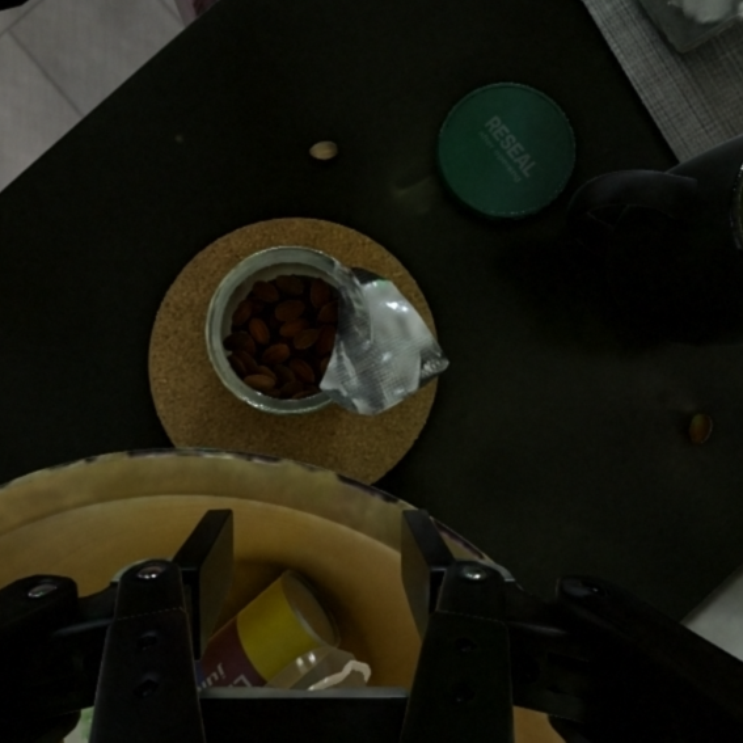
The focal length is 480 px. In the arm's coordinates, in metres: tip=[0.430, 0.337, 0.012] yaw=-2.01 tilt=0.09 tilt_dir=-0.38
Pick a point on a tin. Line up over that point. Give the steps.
Tin: at (287, 330)
Where the gripper would land: (317, 517)
Offset right in the picture ≈ -0.018 m
Offset up in the picture ≈ 0.074 m
Picture right, in the arm's axes = (cos(yaw), sin(yaw)) = (cos(-2.01), sin(-2.01)) = (-0.425, -0.905)
Picture up, in the arm's axes = (-sin(yaw), cos(yaw)) = (0.905, -0.425)
Move = offset right × picture right + offset up × picture up = -0.018 × (-0.425, -0.905) + 0.074 × (0.905, -0.425) = (0.075, -0.015) m
Target = tip + move = (0.430, 0.337) + (0.075, -0.015) = (0.505, 0.322) m
Length of the move = √(0.075² + (-0.015)²) = 0.076 m
Lined up before the move (within 0.02 m)? 0.076 ≥ 0.02, so no
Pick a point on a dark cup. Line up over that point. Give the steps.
Dark cup: at (721, 219)
Where the gripper would land: (317, 517)
Offset right in the picture ≈ 0.173 m
Offset up in the picture ≈ 0.116 m
Picture right, in the arm's axes = (cos(yaw), sin(yaw)) = (cos(-2.01), sin(-2.01)) = (-0.425, -0.905)
Picture up, in the arm's axes = (-sin(yaw), cos(yaw)) = (0.905, -0.425)
Move = offset right × picture right + offset up × picture up = 0.173 × (-0.425, -0.905) + 0.116 × (0.905, -0.425) = (0.031, -0.206) m
Target = tip + move = (0.430, 0.337) + (0.031, -0.206) = (0.461, 0.131) m
Length of the move = √(0.031² + (-0.206)²) = 0.208 m
Lined up before the move (within 0.02 m)? 0.208 ≥ 0.02, so no
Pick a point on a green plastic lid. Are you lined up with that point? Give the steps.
Green plastic lid: at (527, 147)
Where the gripper would land: (317, 517)
Offset right in the picture ≈ 0.131 m
Offset up in the picture ≈ 0.195 m
Picture right, in the arm's axes = (cos(yaw), sin(yaw)) = (cos(-2.01), sin(-2.01)) = (-0.425, -0.905)
Picture up, in the arm's axes = (-sin(yaw), cos(yaw)) = (0.905, -0.425)
Move = offset right × picture right + offset up × picture up = 0.131 × (-0.425, -0.905) + 0.195 × (0.905, -0.425) = (0.121, -0.201) m
Target = tip + move = (0.430, 0.337) + (0.121, -0.201) = (0.551, 0.136) m
Length of the move = √(0.121² + (-0.201)²) = 0.235 m
Lined up (within 0.02 m)? 0.235 ≥ 0.02, so no
